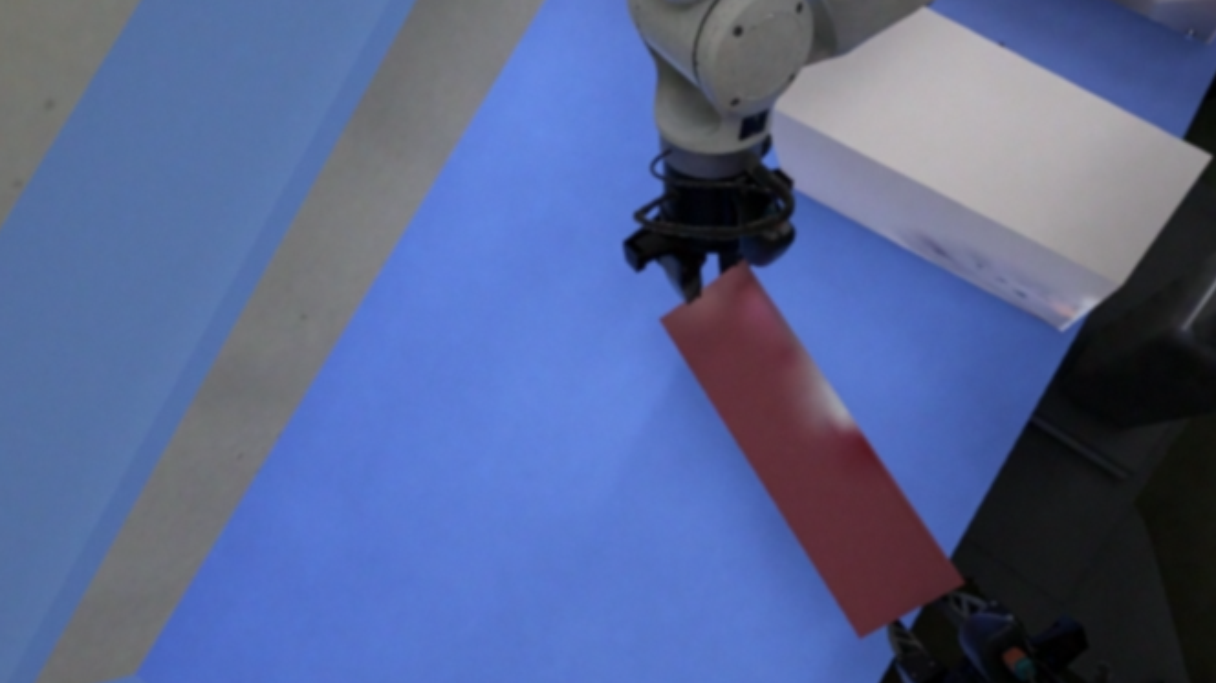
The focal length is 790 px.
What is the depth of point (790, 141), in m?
0.654
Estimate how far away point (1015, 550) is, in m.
1.278
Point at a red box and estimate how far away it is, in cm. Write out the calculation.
Location: (744, 356)
Edges: (701, 294), (912, 611)
Size in the image = sqrt((912 - 701)**2 + (611 - 294)**2) = 381 px
Physical size ~ 29.6 cm
Distance from the camera = focal length * physical size / size in the image = 790 * 29.6 / 381 = 61.4 cm
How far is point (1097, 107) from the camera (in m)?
0.557
